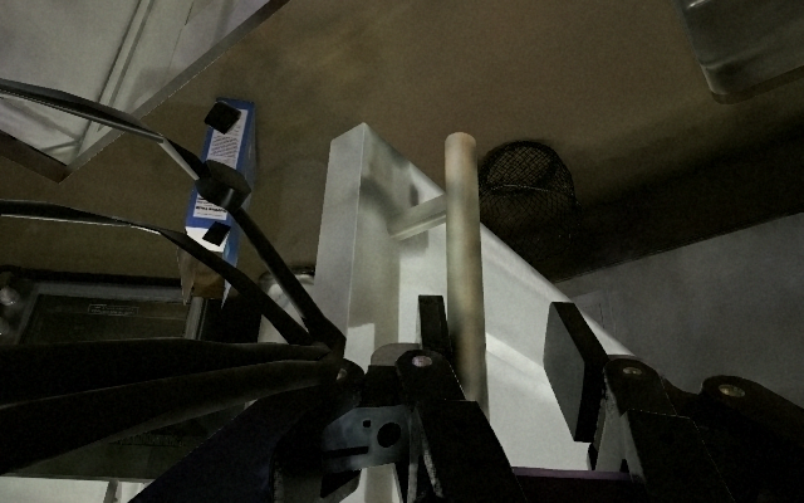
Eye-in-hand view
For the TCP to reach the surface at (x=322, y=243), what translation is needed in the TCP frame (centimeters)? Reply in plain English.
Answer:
5.5 centimeters to the left, 1.4 centimeters up and 3.7 centimeters forward.
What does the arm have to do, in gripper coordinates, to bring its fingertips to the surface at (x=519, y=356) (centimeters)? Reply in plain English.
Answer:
Move 2.7 centimeters to the right, 5.6 centimeters down and 8.2 centimeters forward.
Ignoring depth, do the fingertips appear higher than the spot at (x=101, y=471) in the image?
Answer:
Yes.
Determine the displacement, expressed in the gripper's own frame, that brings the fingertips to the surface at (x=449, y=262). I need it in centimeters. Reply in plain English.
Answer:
The hand-frame displacement from the fingertips to the surface at (x=449, y=262) is 1.2 centimeters to the left, 1.5 centimeters up and 1.4 centimeters forward.
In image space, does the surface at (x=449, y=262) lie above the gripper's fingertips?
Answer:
Yes.
